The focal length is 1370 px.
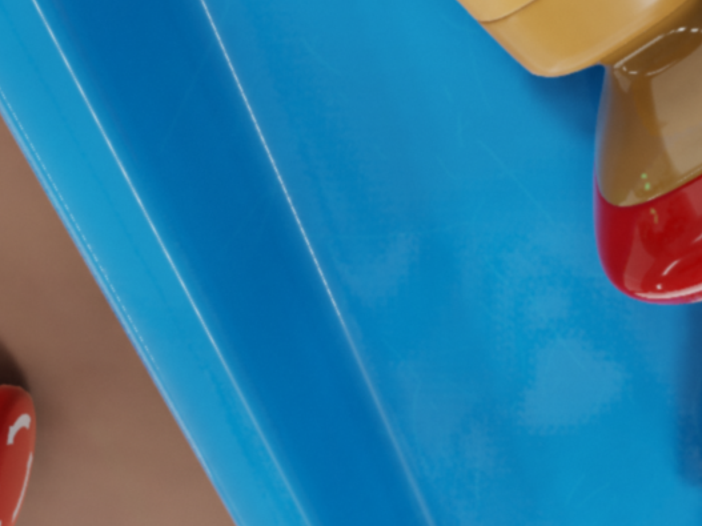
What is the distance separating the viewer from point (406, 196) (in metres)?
0.263

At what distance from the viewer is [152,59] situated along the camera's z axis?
0.229 metres

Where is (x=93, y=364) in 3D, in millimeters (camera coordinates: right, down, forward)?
(-57, 22, 306)

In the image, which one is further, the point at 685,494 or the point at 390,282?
the point at 685,494

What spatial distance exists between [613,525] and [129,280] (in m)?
0.141

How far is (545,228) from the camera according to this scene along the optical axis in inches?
10.41

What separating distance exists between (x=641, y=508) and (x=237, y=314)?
0.117 m

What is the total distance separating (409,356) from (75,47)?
10.9cm

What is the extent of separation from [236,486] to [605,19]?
0.123m

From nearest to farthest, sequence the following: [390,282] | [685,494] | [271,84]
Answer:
[271,84], [390,282], [685,494]

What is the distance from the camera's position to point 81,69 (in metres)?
0.213

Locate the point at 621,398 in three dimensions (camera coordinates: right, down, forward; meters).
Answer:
(0.058, 0.029, 0.292)

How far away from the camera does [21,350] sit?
1.001ft

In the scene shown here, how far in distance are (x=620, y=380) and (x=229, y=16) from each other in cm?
11.4

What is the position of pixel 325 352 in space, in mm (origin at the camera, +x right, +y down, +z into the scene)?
(-5, 18, 283)

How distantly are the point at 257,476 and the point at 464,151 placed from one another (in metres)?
0.075

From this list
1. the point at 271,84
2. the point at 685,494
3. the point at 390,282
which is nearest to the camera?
the point at 271,84

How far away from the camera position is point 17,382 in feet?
1.023

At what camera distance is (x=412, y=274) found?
0.904 feet

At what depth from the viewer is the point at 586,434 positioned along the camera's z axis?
0.300m

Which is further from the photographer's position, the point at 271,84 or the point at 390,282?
the point at 390,282

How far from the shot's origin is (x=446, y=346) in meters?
0.287
